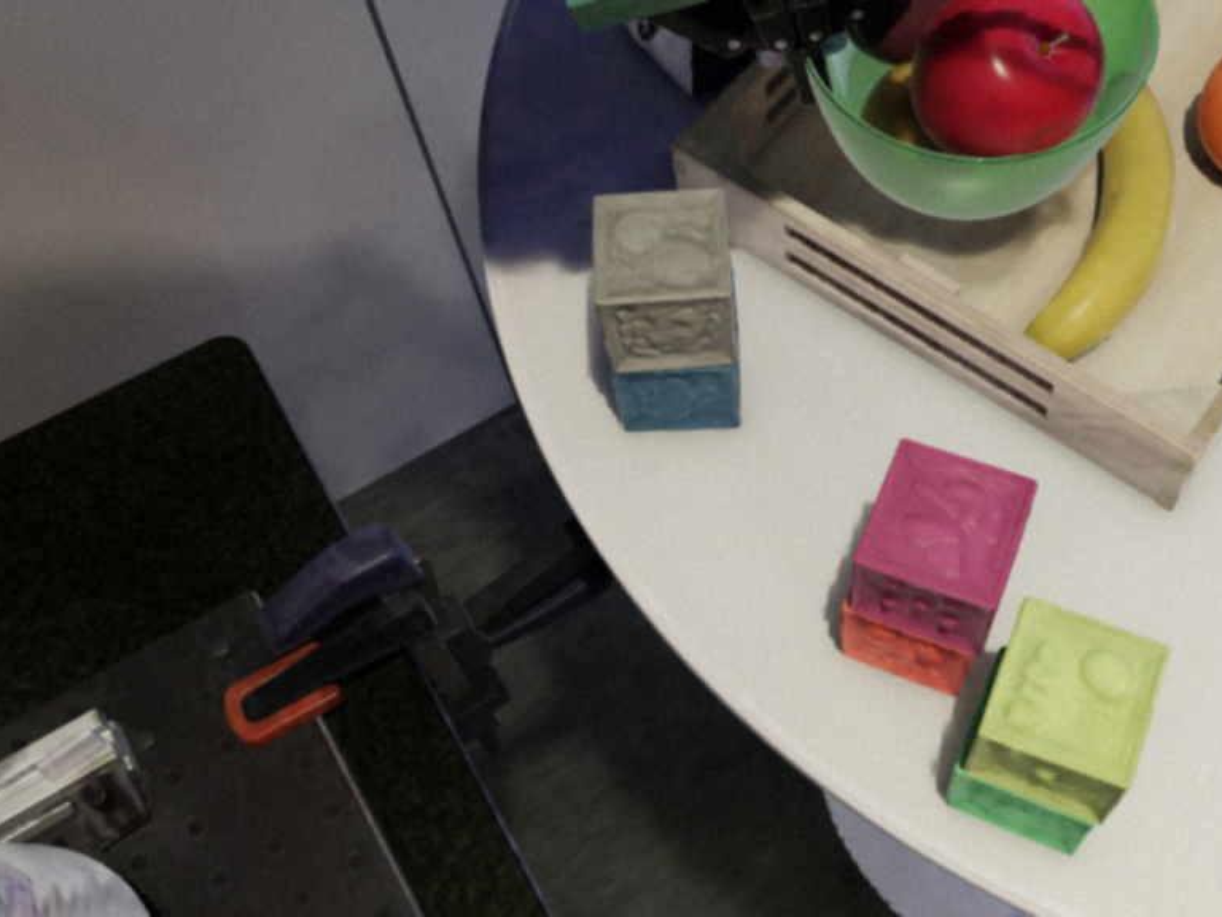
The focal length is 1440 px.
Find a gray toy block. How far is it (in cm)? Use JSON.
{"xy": [672, 319], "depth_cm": 58.3}
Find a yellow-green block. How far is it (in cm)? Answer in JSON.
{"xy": [1085, 675], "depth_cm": 49.7}
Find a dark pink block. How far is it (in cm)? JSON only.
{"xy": [955, 508], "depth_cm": 52.8}
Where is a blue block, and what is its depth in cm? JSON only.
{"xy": [673, 394], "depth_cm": 63.5}
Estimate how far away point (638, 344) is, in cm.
59.8
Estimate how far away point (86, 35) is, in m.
1.147
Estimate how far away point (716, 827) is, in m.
1.642
